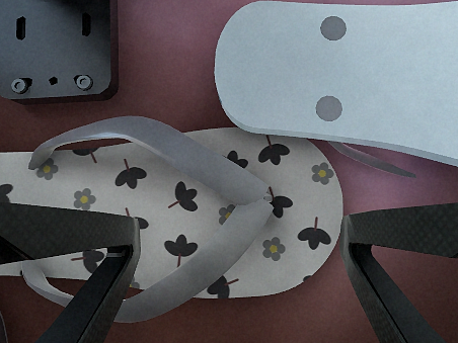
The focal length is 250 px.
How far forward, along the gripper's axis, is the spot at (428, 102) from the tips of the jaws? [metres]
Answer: 0.05 metres
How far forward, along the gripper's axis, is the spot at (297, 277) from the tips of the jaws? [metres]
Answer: 0.05 metres
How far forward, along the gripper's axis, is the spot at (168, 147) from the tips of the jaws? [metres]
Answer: 0.03 metres
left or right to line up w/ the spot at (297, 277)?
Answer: right
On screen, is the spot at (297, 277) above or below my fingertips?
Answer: below
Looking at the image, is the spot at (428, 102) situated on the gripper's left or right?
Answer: right
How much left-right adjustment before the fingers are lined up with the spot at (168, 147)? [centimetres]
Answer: 3 centimetres to the left
